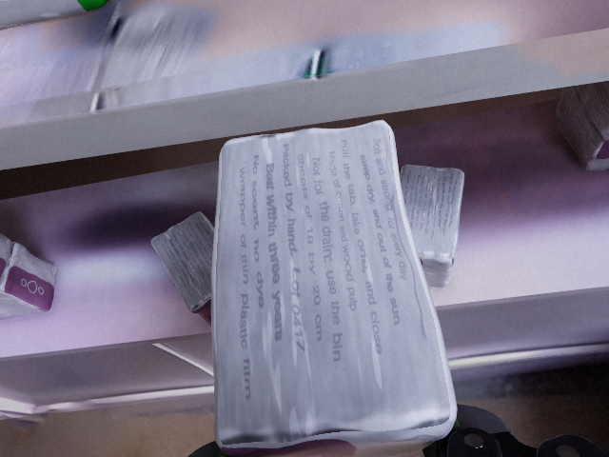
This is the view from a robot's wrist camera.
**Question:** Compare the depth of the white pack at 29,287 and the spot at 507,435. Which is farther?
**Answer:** The white pack at 29,287 is deeper.

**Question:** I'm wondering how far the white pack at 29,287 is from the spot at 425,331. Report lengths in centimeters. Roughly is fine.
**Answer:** 52 centimeters or so.

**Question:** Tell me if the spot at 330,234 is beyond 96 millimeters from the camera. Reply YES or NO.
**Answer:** YES

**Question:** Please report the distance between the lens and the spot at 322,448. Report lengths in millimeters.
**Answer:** The spot at 322,448 sits about 113 millimeters away.

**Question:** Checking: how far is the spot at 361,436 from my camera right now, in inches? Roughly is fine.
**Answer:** Looks like 4 inches.

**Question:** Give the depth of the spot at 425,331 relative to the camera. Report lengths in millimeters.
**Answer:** Approximately 116 millimeters.

